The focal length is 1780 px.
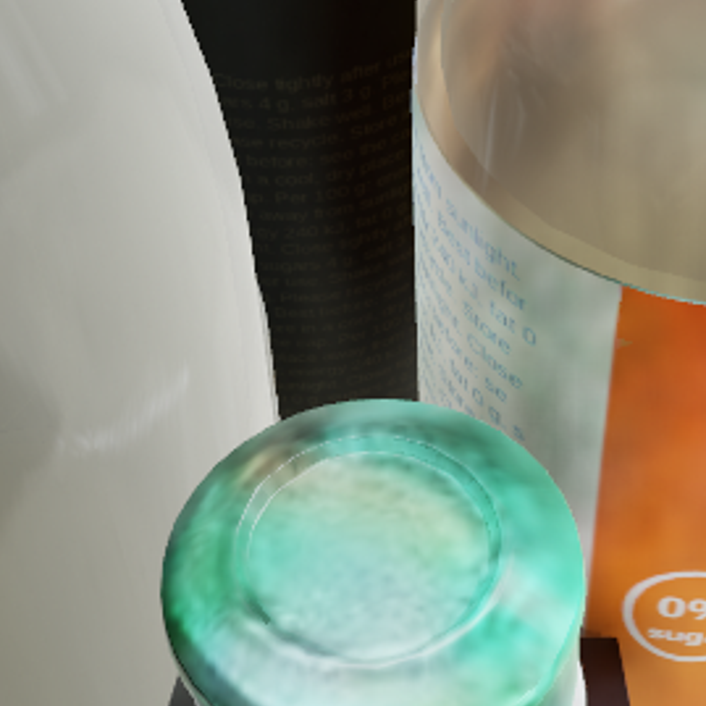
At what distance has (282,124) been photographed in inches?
9.89

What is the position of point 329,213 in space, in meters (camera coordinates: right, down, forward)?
(-0.003, -0.021, 0.266)

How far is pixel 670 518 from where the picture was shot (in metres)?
0.191

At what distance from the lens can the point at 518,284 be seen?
0.176m

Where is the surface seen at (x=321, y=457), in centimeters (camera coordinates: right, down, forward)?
(-0.3, 1.0, 17.7)

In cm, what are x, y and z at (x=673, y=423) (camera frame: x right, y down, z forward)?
(3.2, 0.7, 17.9)

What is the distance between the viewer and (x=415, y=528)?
17.1cm

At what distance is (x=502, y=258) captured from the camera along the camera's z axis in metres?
0.175

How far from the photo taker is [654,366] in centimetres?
17.3

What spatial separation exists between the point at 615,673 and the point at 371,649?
0.167 feet

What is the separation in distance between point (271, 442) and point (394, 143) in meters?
0.090

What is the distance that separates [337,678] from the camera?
161mm

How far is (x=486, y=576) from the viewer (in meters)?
0.167

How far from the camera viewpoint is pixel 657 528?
0.194m
